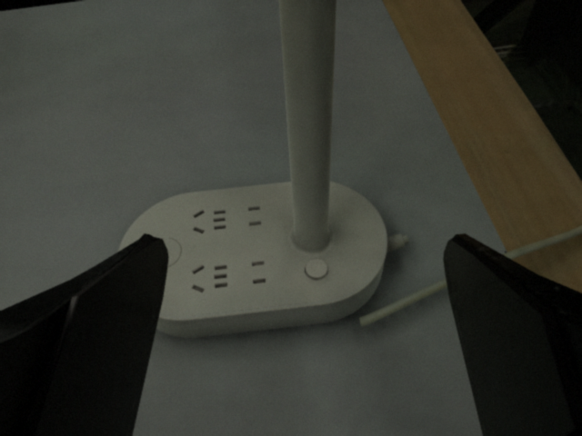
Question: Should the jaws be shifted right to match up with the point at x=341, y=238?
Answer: Yes.

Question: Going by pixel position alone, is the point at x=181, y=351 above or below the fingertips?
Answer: Below.

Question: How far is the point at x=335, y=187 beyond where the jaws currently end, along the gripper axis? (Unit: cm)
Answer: Approximately 13.4 centimeters.

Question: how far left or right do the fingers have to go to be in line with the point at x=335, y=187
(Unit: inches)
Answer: Right: 1.0 inches.

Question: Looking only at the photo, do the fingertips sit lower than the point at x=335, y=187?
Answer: Yes.

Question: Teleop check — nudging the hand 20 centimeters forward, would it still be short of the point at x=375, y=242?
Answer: No.

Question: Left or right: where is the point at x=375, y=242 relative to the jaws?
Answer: Right.

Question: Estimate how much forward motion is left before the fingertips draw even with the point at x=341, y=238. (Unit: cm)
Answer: Approximately 9.2 centimeters.

